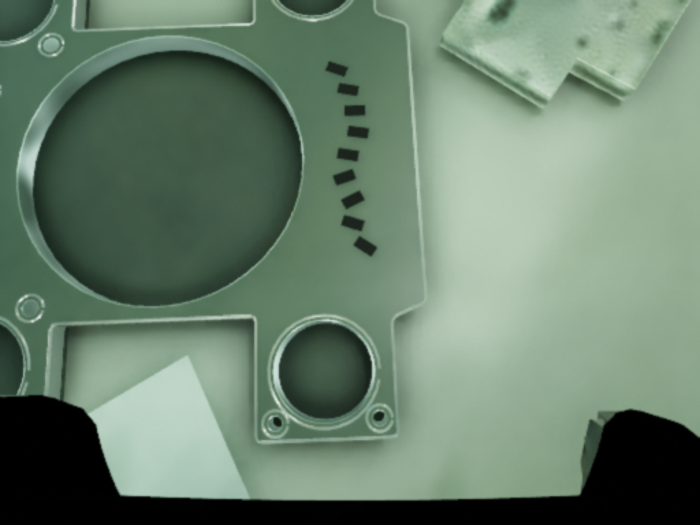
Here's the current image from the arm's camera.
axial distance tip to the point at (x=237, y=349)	5.5 cm.
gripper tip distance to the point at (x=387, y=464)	5.5 cm.
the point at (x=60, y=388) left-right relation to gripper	Left.
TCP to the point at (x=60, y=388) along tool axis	4.8 cm.
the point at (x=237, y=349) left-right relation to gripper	Left.
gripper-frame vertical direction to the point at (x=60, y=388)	Down.
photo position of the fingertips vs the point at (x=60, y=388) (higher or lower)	Lower.
